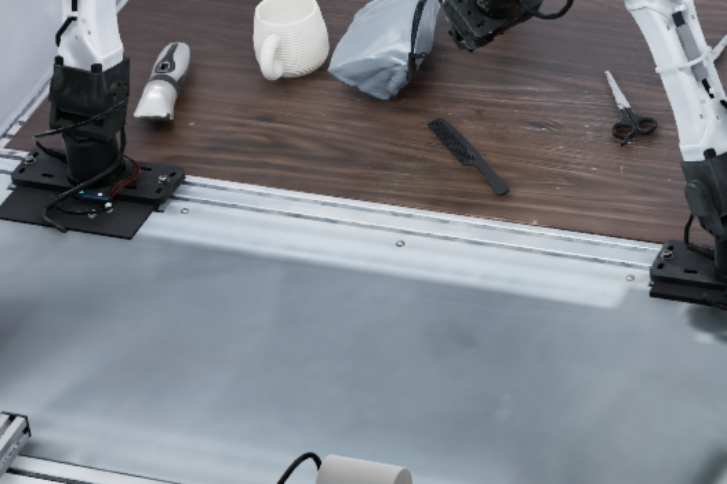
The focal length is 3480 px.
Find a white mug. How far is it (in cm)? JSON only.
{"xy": [287, 21], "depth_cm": 429.9}
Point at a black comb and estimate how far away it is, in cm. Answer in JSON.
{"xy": [455, 141], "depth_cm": 409.1}
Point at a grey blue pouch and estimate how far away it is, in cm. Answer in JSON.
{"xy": [384, 65], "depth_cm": 415.2}
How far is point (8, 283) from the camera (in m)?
3.943
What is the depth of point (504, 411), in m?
3.654
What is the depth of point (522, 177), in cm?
402.0
